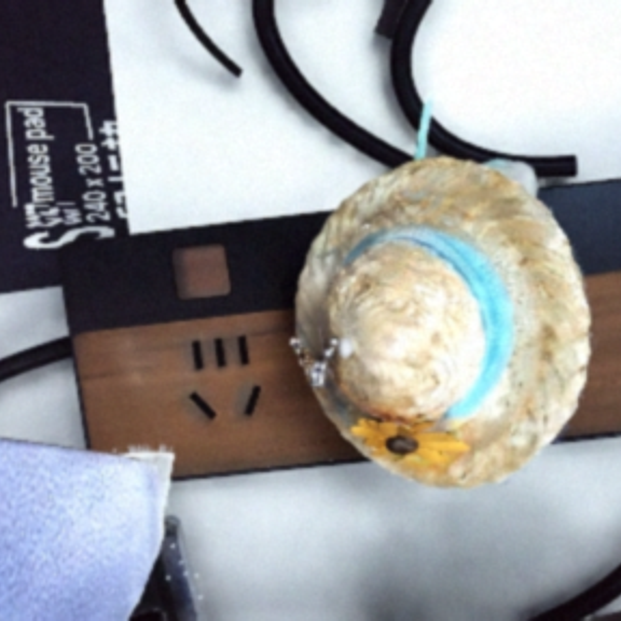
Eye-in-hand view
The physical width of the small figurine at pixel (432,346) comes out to 2.9 inches.
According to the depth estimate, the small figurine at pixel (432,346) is 6.5 inches from the camera.
